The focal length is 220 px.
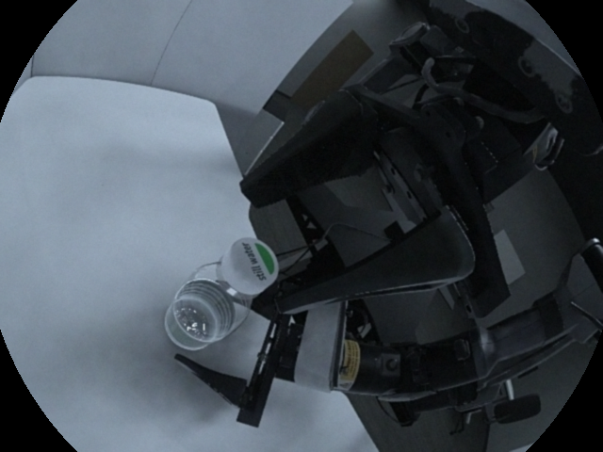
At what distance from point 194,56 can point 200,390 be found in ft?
2.361

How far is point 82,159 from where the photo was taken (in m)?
0.212

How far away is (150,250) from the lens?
0.238 metres

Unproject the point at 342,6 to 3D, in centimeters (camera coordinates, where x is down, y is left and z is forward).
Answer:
(-68.5, -12.8, 42.9)

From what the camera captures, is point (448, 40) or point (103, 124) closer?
point (448, 40)

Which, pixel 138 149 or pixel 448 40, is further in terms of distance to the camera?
pixel 138 149

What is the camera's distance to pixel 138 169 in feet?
0.935

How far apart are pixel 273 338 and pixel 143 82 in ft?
2.261

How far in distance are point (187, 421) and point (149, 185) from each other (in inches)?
12.94

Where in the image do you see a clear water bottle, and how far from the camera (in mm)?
(195, 325), 133 mm

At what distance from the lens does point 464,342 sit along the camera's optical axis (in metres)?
0.140

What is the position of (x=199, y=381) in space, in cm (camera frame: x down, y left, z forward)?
(17.6, 11.5, 18.5)

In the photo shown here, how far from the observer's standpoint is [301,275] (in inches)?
29.86

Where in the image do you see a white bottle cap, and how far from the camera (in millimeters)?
(243, 270), 108 millimeters

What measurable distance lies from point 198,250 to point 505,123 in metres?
0.341

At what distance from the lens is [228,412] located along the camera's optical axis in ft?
0.586

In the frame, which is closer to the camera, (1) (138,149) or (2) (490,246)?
(2) (490,246)

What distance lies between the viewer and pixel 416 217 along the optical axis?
102 millimetres

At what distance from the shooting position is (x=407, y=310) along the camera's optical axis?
507 mm
